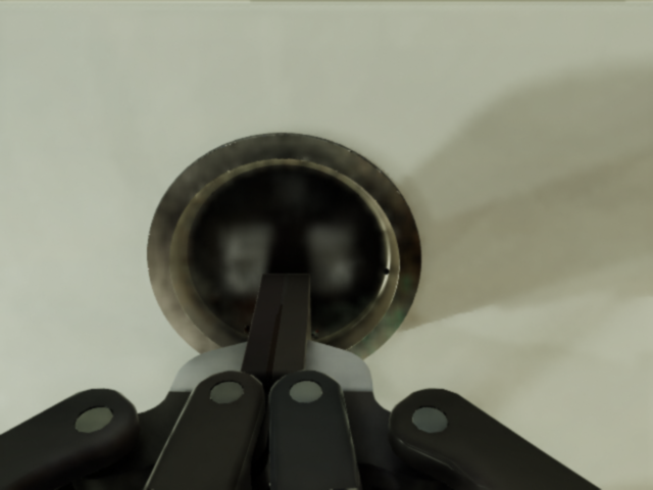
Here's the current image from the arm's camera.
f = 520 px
1. What is the Euclidean distance between point (475, 446) and point (5, 441) (inches)?
Approx. 2.6 in.
2. I'd like the distance from the camera to point (488, 421). [inches]
Approx. 3.0 in.
3. Camera-to-point (5, 441) range (inches)?
Approx. 2.9 in.
